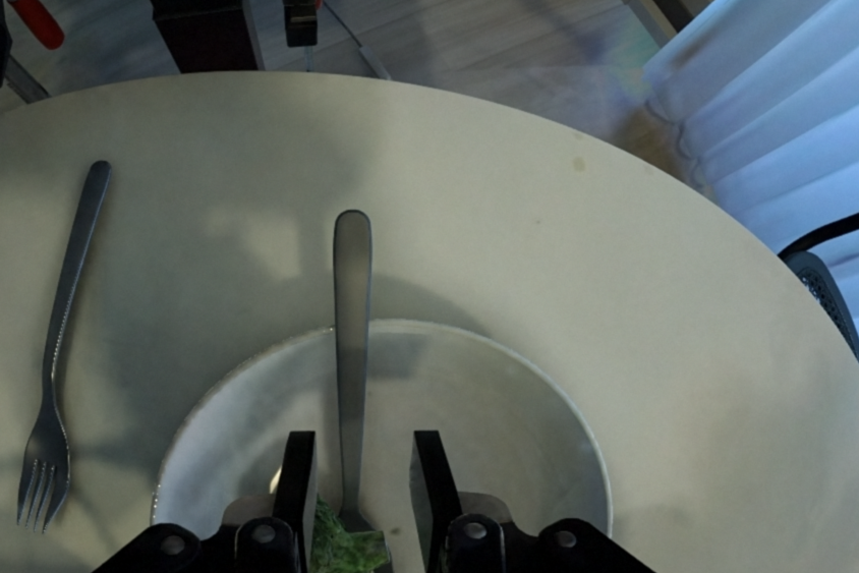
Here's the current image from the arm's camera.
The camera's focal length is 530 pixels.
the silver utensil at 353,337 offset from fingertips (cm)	0.2 to the left, then 1.6 up, then 4.9 forward
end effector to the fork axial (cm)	6.8
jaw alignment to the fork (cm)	15.7 to the left, then 5.8 down
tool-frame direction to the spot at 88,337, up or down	down
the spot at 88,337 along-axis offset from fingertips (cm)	9.6
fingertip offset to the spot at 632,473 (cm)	14.1 to the right, then 8.0 down, then 6.9 forward
